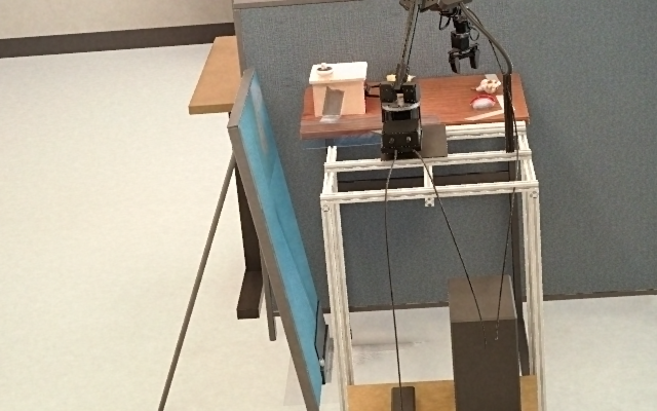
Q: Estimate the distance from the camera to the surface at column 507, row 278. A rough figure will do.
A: Seen from the camera, the surface at column 507, row 278 lies at a depth of 397 cm.
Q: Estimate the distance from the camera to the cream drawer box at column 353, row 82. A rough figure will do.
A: Seen from the camera, the cream drawer box at column 353, row 82 lies at a depth of 422 cm.
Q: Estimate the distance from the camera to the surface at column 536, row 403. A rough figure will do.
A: Seen from the camera, the surface at column 536, row 403 lies at a depth of 398 cm.
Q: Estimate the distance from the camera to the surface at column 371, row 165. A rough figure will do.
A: Seen from the camera, the surface at column 371, row 165 lies at a depth of 384 cm.
